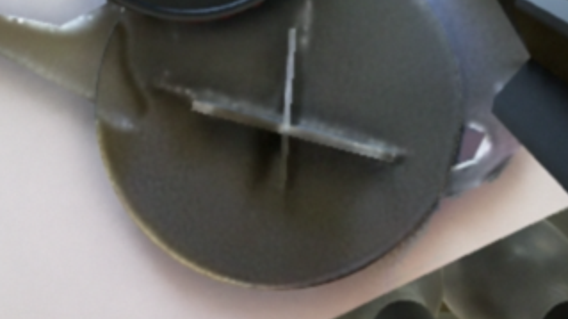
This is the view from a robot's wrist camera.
How far ahead along the tool axis is the point at x=150, y=15 from the TCP?
3.9 cm.
remaining fingertip advance to the point at x=415, y=152?
4.0 cm forward.
sideways + vertical offset from gripper axis to the point at x=415, y=152
Translate 4.9 cm right and 4.6 cm down.
Is the point at x=150, y=15 left or right of the robot hand?
Easy: left.
